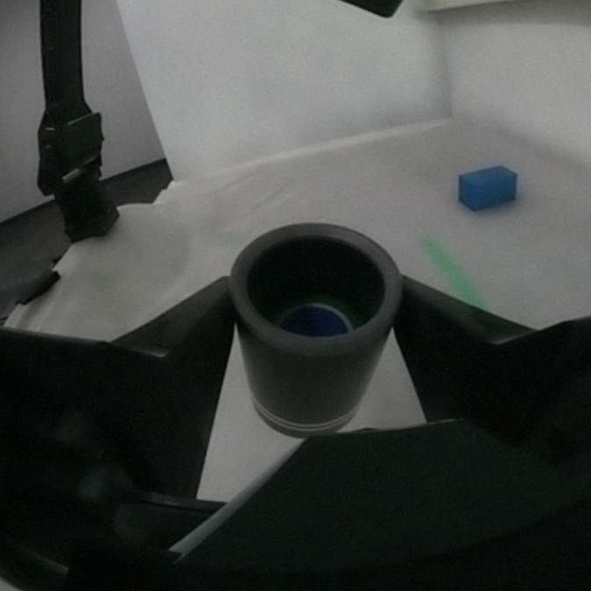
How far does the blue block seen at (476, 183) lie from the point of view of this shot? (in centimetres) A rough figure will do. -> 39 cm
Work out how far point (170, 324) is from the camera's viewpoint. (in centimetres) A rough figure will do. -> 7 cm
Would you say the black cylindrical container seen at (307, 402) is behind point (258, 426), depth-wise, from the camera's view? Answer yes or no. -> no
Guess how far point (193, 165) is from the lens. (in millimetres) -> 780 mm
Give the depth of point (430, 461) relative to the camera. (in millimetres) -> 26 mm
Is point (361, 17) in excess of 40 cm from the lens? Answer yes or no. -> yes
